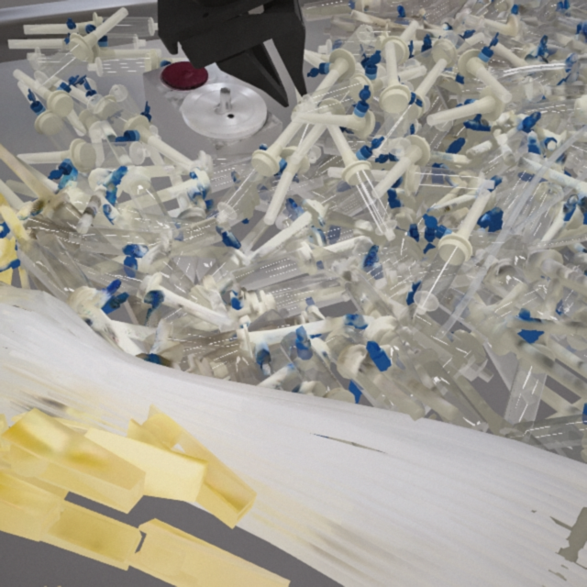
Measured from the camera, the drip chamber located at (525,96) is 0.411 metres away.
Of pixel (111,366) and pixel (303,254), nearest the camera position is pixel (111,366).
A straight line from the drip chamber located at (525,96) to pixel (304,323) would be 0.199 metres long.
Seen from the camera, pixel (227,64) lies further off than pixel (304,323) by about 0.060 metres.
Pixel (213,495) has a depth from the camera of 0.253 metres.
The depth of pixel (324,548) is 0.262 metres.
